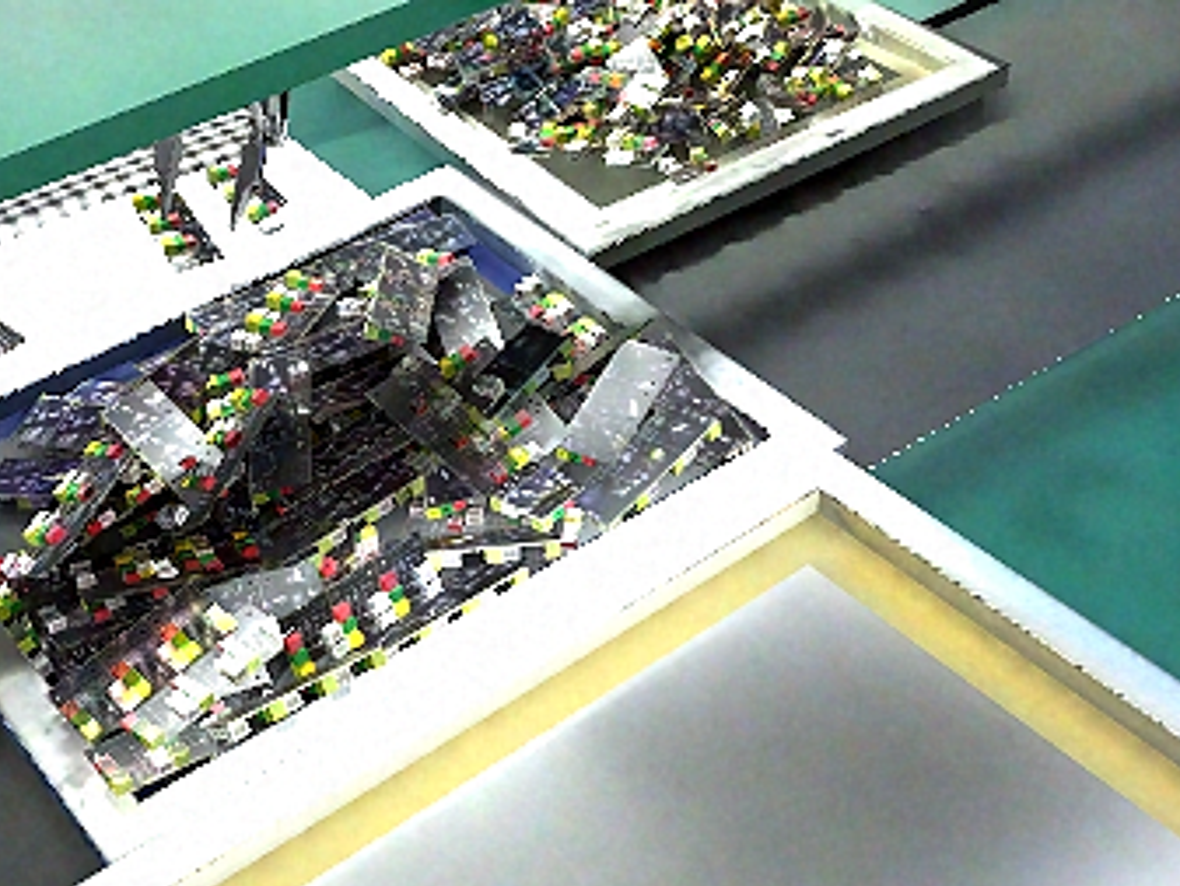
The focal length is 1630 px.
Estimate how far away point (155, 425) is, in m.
1.03
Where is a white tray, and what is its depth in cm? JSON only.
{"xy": [621, 208], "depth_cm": 122.4}
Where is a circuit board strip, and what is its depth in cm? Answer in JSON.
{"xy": [71, 513], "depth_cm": 100.1}
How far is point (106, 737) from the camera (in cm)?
91.0
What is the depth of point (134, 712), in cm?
89.0
